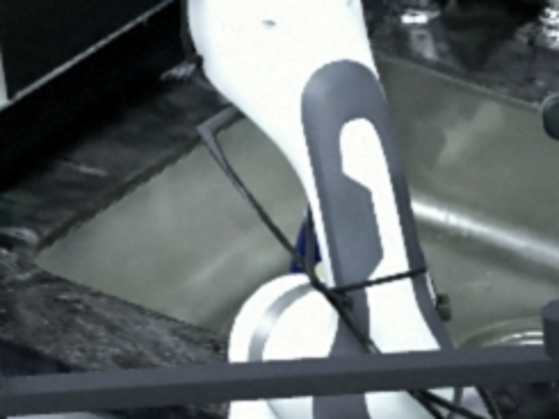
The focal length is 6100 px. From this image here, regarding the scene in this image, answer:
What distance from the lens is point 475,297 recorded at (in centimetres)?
470.5

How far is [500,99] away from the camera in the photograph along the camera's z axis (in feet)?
15.429

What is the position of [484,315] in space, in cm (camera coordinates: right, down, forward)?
(15.7, 8.1, 468.3)

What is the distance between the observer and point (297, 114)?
383.8 centimetres

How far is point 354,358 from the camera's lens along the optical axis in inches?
148.53

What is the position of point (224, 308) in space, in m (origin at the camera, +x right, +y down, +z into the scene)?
(-0.042, 0.077, 4.715)

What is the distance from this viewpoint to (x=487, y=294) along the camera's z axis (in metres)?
4.706

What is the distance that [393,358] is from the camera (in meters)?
3.768

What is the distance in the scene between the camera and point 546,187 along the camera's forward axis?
471.1cm

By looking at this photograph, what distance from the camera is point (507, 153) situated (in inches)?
185.98

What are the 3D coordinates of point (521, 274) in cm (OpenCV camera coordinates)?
(18.7, 5.0, 472.2)

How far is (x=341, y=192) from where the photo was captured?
3837 mm
